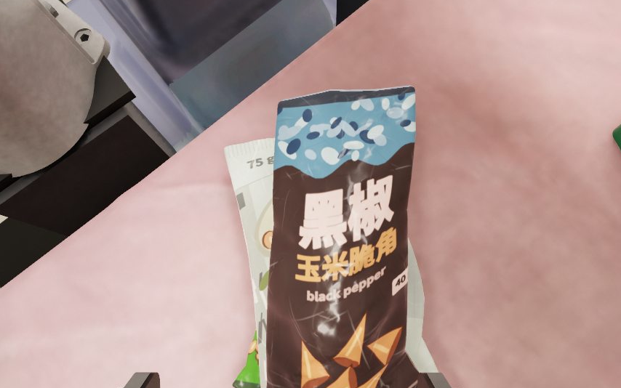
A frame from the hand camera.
Q: How far does the spot at 328,277 lie from the point of view of this shot?
A: About 211 mm
Q: Guess how far the spot at 396,171 is from the lens.
A: About 238 mm
Q: Give an estimate of the distance between the spot at 330,96 and the spot at 19,77.
A: About 224 mm
Q: Between the spot at 330,96 and the spot at 126,152, which is further from where the shot was taken?
A: The spot at 126,152
Q: What's the depth of the spot at 150,91 in this frame?
A: About 773 mm
Q: Say the depth of the spot at 290,248.
A: About 231 mm
